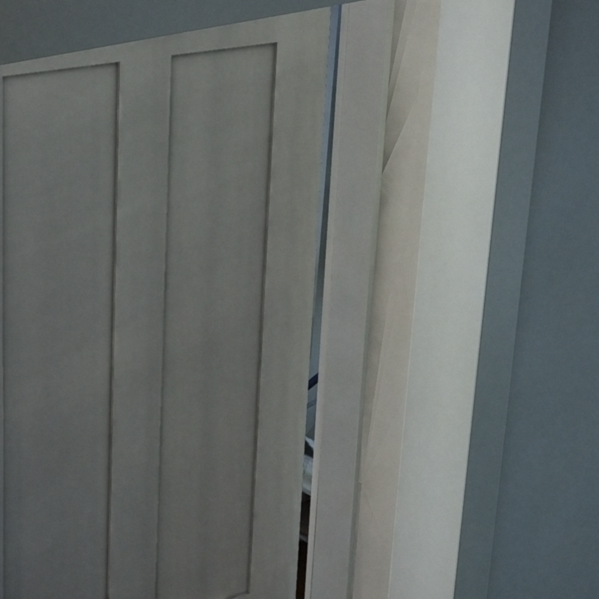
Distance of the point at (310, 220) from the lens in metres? 3.92 metres.
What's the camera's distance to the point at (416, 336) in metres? 3.68 metres.
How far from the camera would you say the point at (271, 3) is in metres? 2.98 metres.
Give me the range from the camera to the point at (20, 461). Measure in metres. 3.74 metres.
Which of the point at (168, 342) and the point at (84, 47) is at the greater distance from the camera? The point at (168, 342).
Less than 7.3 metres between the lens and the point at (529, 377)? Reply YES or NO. YES.
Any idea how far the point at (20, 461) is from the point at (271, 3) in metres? 1.14 metres.
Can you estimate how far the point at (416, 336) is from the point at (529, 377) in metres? 0.22 metres.
